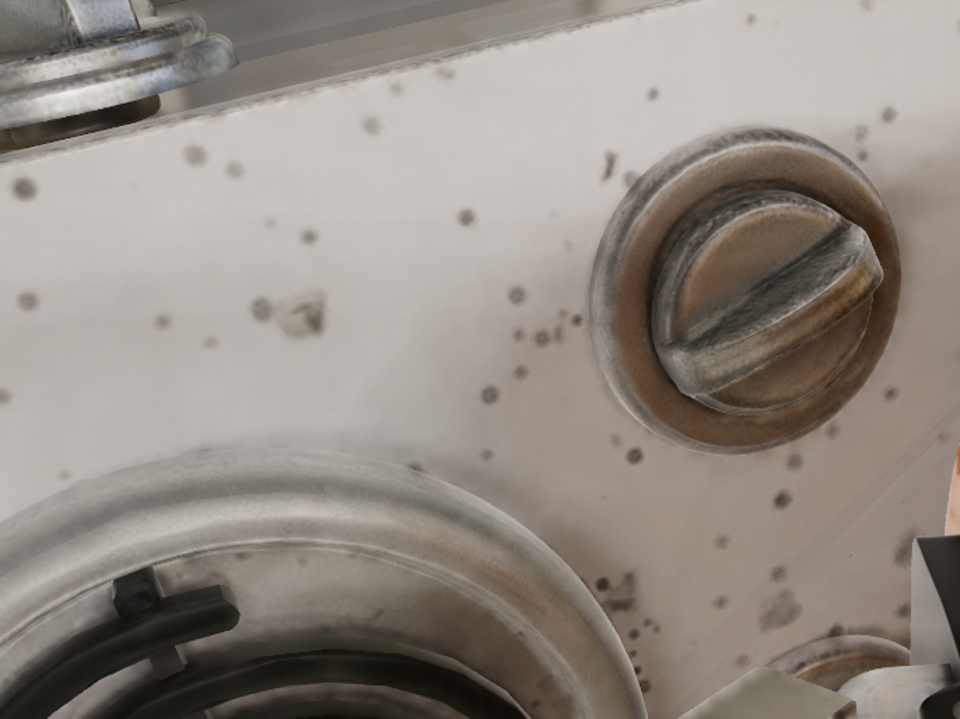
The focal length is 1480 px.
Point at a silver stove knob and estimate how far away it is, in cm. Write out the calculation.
Position in the image: (745, 328)
Opposite edges: (710, 406), (813, 200)
Size in the image = √((813 − 710)² + (406 − 200)²) = 230 px
Physical size ≈ 3.6 cm
Distance = focal length × physical size ÷ size in the image = 1480 × 3.6 ÷ 230 = 23.2 cm
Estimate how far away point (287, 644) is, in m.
0.22
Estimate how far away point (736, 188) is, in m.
0.23
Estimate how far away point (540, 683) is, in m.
0.25
